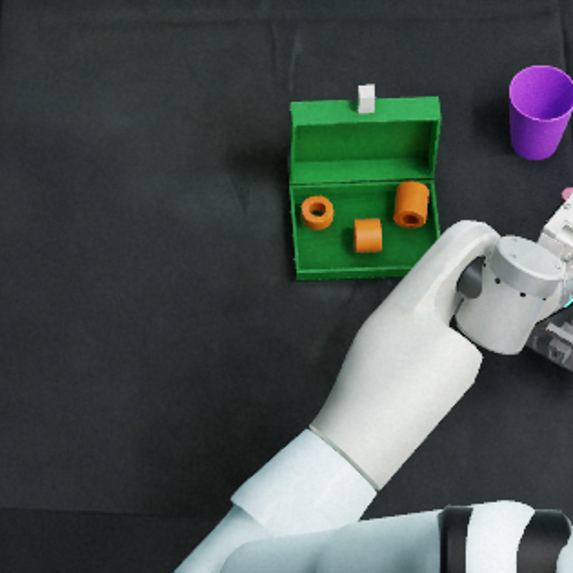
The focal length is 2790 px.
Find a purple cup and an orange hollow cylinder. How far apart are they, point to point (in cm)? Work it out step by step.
Purple cup: at (530, 115), depth ≈ 266.7 cm
Orange hollow cylinder: at (408, 211), depth ≈ 258.0 cm
Difference in the image plane ≈ 15.2 cm
Depth difference = 266.7 - 258.0 = 8.7 cm
Distance = √(difference in the image plane² + depth difference²) = √(15.2² + 8.7²) = 17.5 cm
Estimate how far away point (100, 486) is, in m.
2.456
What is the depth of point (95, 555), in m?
2.512
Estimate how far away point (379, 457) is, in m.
2.147
